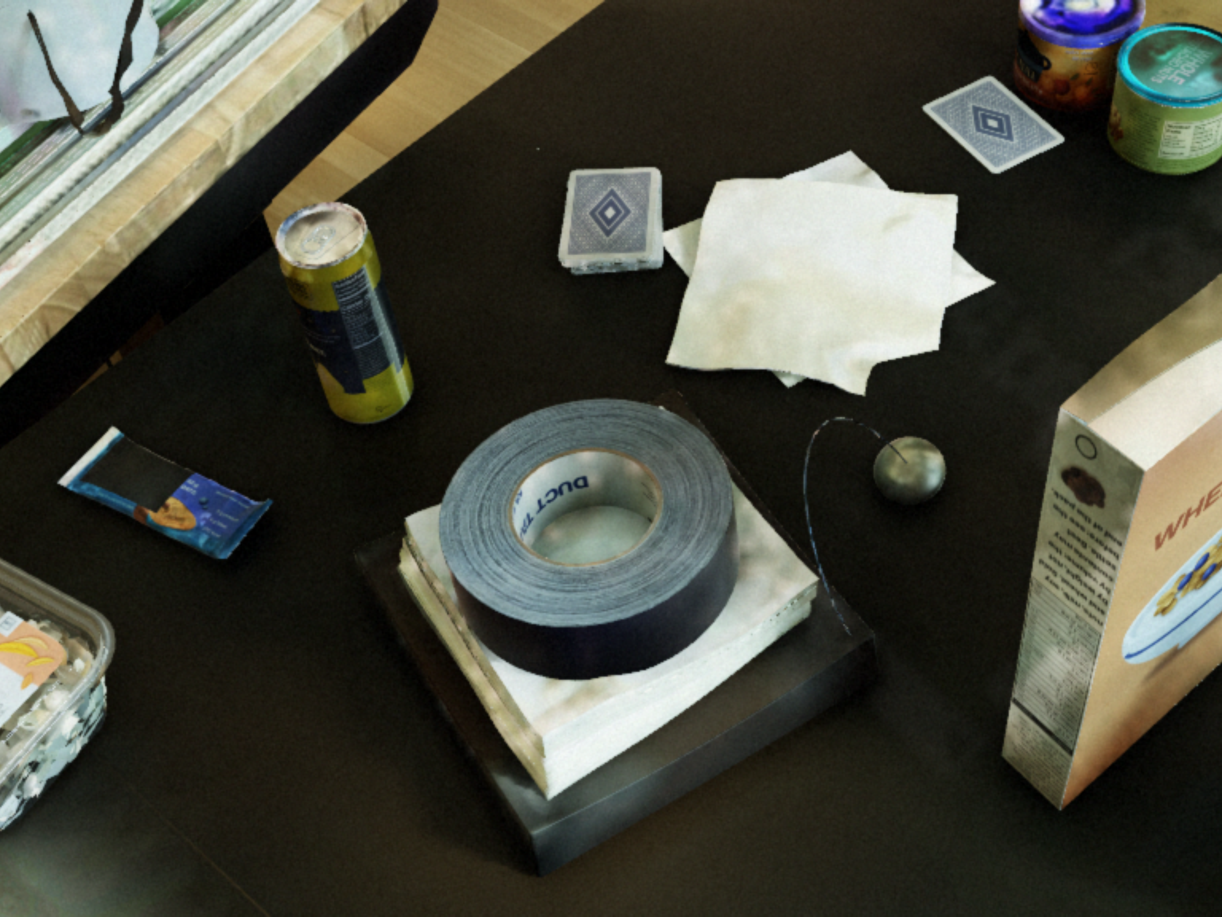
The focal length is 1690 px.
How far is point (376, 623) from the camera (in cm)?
98.9
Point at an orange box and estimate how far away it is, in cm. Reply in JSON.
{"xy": [1195, 546], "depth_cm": 76.6}
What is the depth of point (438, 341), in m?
1.126
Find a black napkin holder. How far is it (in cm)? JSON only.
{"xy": [812, 674], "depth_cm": 90.2}
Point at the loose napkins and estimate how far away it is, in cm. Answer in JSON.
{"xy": [766, 292], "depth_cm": 111.2}
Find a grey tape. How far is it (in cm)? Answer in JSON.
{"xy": [656, 616], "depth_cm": 83.8}
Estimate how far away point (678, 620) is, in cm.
85.0
